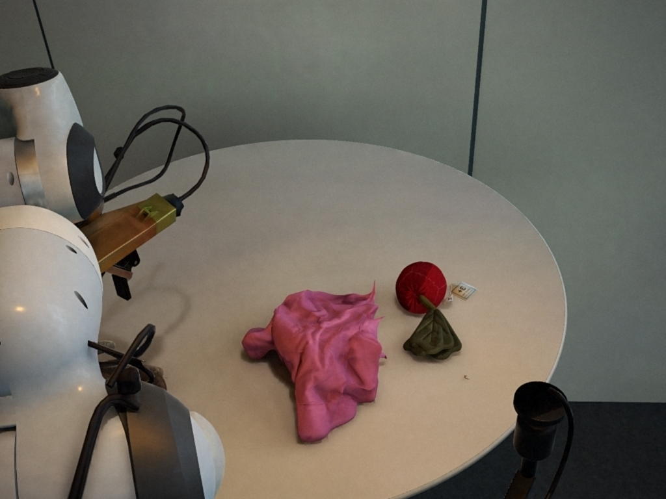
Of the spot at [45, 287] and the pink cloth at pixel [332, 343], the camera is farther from the pink cloth at pixel [332, 343].
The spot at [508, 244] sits 1.4 m from the camera.
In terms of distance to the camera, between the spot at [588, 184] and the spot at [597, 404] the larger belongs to the spot at [597, 404].
